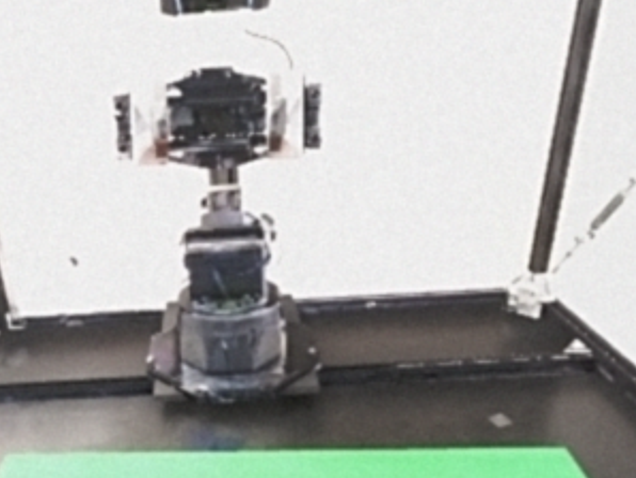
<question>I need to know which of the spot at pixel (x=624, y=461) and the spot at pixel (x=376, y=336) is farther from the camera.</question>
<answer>The more distant is the spot at pixel (x=376, y=336).</answer>
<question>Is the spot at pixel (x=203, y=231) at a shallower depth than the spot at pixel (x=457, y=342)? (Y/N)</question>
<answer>Y.</answer>
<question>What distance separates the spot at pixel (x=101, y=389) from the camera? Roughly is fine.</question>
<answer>27 inches, roughly.</answer>
